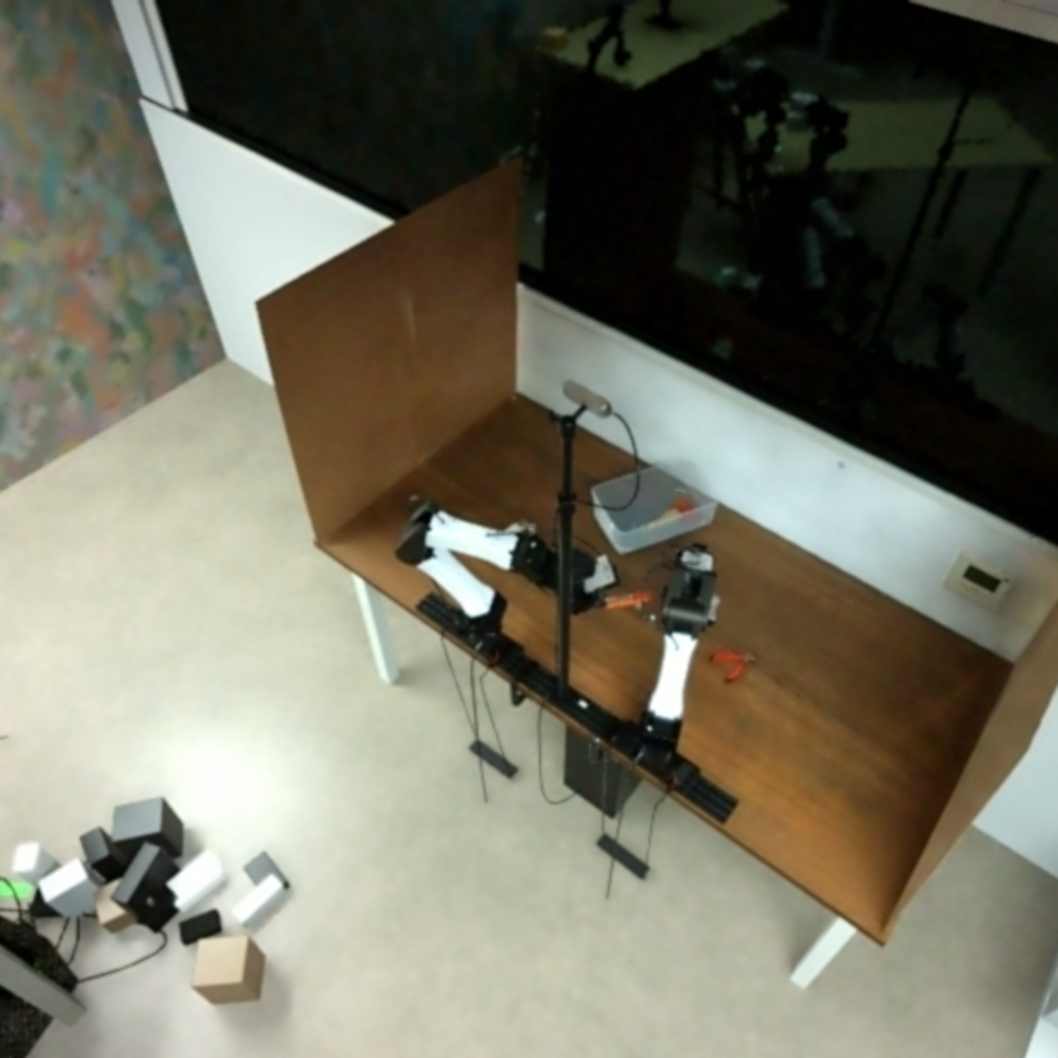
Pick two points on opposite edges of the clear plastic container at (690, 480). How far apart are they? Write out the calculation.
Actual size ≈ 32.7 cm
Opposite edges: (600, 524), (713, 483)
Size in pixels = √((713 - 600)² + (524 - 483)²) = 120 px
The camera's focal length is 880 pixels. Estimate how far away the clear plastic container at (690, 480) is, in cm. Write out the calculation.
Depth = focal length · actual size / size in pixels = 880 · 32.7 / 120 = 239.8 cm
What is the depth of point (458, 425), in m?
2.573
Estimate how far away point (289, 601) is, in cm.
308.0
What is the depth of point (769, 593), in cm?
227.1
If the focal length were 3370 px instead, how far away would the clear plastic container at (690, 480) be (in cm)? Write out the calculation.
Depth = focal length · actual size / size in pixels = 3370 · 32.7 / 120 = 918.3 cm
